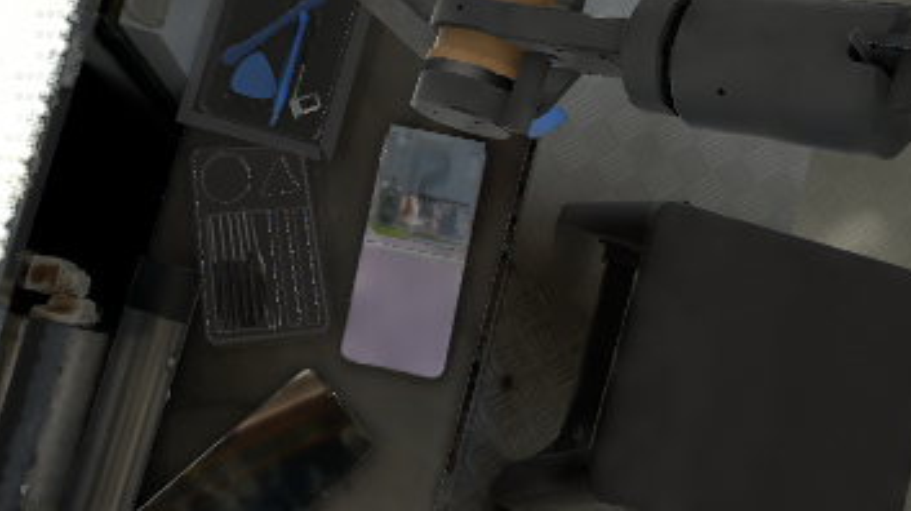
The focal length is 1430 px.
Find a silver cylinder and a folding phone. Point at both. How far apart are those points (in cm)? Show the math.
Silver cylinder: at (122, 393), depth ≈ 94.7 cm
Folding phone: at (416, 336), depth ≈ 99.3 cm
Gap in the image plane ≈ 19.8 cm
Depth gap = 99.3 - 94.7 = 4.6 cm
Straight-line distance = sqrt(gap in the image plane^2 + depth gap^2) = sqrt(19.8^2 + 4.6^2) = 20.3 cm
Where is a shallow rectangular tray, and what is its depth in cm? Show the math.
Location: (347, 27)
Opposite edges: (211, 1), (363, 42)
Apparent span = sqrt((363 - 211)^2 + (42 - 1)^2) = 157 px
True span ≈ 11.3 cm
Distance from the camera = focal length * true span / apparent span = 1430 * 11.3 / 157 = 102.9 cm
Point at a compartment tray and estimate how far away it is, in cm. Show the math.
Location: (220, 187)
Opposite edges: (250, 147), (269, 340)
Apparent span = sqrt((269 - 250)^2 + (340 - 147)^2) = 194 px
True span ≈ 13.6 cm
Distance from the camera = focal length * true span / apparent span = 1430 * 13.6 / 194 = 100.2 cm
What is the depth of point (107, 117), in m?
0.99
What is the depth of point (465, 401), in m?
1.03
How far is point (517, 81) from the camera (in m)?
0.67
